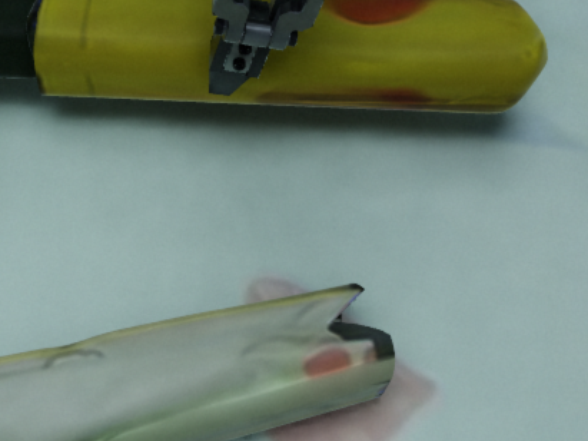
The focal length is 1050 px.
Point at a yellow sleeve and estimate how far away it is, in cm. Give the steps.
Location: (108, 20)
Edges: (34, 35), (547, 56)
Size in pixels = √((547 − 34)² + (56 − 35)²) = 513 px
True size ≈ 20.9 cm
Depth = focal length × true size ÷ size in pixels = 1050 × 20.9 ÷ 513 = 42.8 cm
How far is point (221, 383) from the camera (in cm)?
37.8
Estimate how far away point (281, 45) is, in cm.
38.1
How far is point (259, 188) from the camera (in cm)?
46.9
